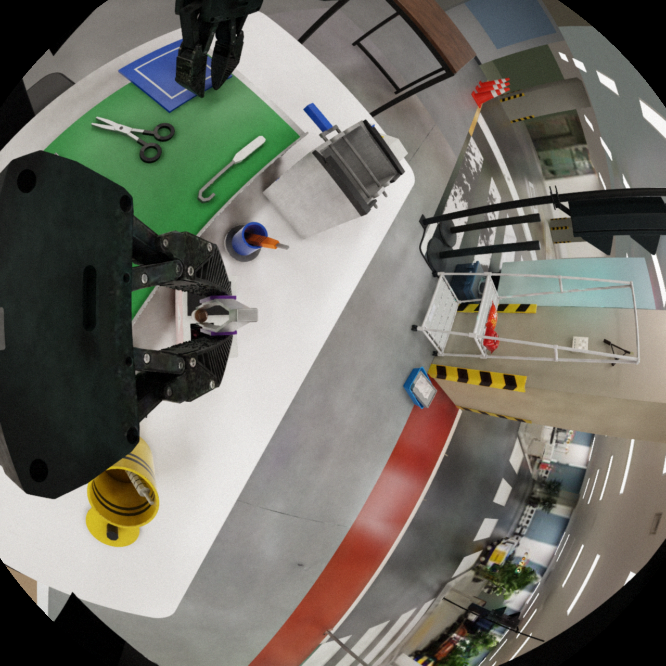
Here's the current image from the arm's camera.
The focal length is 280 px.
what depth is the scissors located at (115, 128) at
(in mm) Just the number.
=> 183
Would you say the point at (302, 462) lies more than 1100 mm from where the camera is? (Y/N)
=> Y
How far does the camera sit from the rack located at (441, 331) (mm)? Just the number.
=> 1772
